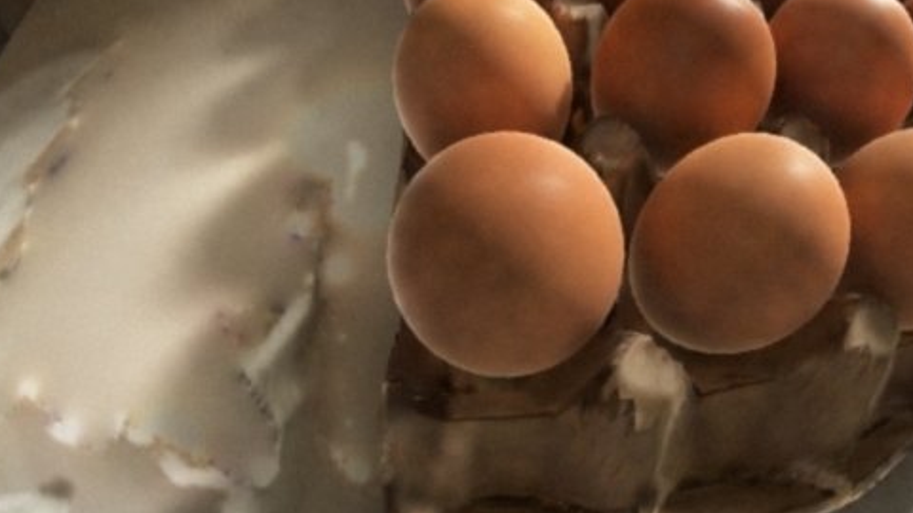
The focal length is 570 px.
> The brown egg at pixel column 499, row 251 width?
around 3.9 centimeters
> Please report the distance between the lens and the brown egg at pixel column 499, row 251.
around 8.2 centimeters
